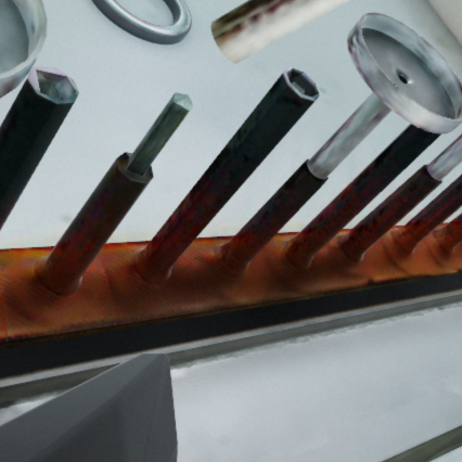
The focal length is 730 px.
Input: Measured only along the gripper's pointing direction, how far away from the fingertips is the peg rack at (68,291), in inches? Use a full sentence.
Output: The remaining forward travel before the fingers are even with the peg rack at (68,291) is 9.0 in.
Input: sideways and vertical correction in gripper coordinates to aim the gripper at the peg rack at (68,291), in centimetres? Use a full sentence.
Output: Move the gripper 12.4 cm to the left and 11.5 cm down.
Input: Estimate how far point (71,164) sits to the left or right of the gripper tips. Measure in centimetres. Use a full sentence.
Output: The lateral shift required before the jaws line up with point (71,164) is 15.8 cm to the left.
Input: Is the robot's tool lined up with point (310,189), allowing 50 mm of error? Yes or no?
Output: No.
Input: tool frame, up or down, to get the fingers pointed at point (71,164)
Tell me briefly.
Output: Move down.
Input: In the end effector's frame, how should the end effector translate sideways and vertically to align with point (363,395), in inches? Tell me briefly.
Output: Move 0.6 in to the right and 9.3 in down.
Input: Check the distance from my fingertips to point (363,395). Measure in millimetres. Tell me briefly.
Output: Measured from the fingertips, point (363,395) is 394 mm away.
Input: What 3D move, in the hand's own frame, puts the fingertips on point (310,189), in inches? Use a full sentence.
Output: It's 0.6 in to the left, 3.3 in down and 10.9 in forward.
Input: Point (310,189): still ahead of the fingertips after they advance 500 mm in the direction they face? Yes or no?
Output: No.
